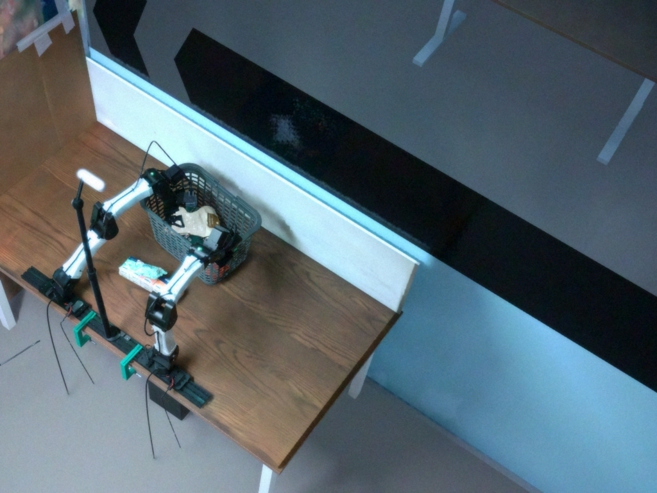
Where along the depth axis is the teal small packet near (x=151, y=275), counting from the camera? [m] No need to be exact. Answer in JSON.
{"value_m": 3.3}
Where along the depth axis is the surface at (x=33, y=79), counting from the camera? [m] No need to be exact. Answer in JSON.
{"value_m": 3.3}
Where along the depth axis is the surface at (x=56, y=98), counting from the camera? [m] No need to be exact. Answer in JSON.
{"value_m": 3.5}
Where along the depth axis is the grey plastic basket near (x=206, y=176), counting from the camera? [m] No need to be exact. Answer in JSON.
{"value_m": 3.4}
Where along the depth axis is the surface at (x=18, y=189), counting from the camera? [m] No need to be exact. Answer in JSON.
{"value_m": 3.6}
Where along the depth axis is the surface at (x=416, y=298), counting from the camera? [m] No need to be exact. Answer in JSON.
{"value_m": 3.4}
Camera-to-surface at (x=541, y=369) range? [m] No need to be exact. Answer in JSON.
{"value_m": 3.2}
